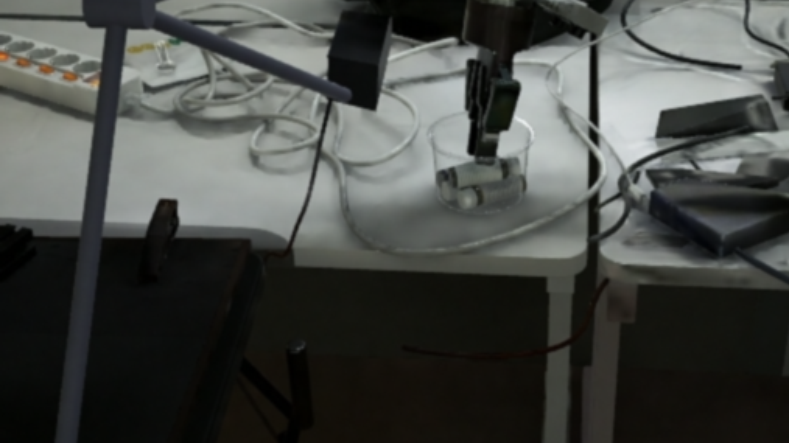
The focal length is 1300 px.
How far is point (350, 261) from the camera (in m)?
1.38
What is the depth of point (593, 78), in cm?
208.4
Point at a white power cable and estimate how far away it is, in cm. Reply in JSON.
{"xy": [338, 160], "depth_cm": 151.0}
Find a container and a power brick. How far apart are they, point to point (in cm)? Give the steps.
Container: pixel (481, 182), depth ≈ 140.7 cm
Power brick: pixel (747, 224), depth ≈ 135.9 cm
Difference across the image ≈ 28.2 cm
Depth difference = 140.7 − 135.9 = 4.8 cm
Distance = √(difference across the image² + depth difference²) = √(28.2² + 4.8²) = 28.6 cm
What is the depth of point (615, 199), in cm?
146.2
